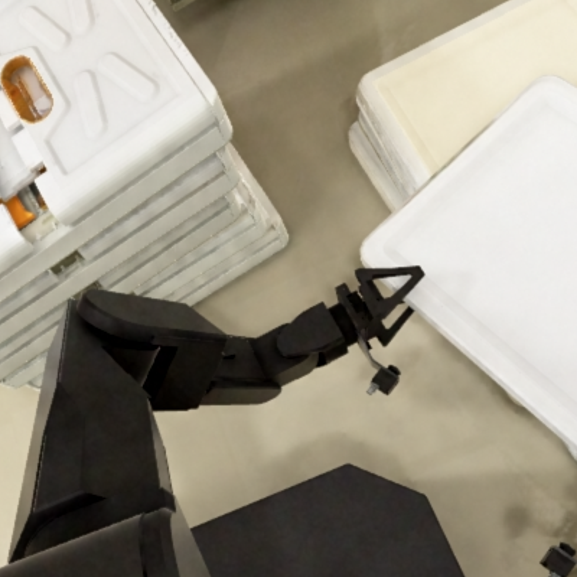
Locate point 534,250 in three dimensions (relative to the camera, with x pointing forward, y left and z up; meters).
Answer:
(0.829, -0.300, 0.043)

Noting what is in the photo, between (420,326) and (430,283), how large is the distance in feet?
0.593

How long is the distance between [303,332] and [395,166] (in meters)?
0.329

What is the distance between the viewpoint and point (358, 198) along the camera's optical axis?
110.2 cm

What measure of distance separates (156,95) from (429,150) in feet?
1.331

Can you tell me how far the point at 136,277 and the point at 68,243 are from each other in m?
0.164

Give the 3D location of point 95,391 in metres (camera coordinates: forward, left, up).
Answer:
(0.450, 0.142, -0.076)

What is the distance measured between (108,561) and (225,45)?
1182 millimetres

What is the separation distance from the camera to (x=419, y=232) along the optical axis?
86.2 centimetres

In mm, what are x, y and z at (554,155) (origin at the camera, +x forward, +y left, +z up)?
(871, -335, 165)

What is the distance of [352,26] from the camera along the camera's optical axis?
123.5 cm

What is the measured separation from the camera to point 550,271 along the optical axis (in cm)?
81.5

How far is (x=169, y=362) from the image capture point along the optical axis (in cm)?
62.3

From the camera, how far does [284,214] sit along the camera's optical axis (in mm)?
1118

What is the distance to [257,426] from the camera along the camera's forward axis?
0.986 metres

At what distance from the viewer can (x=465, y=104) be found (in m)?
0.966

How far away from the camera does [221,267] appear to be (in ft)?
3.427

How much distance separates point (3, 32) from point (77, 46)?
0.117m
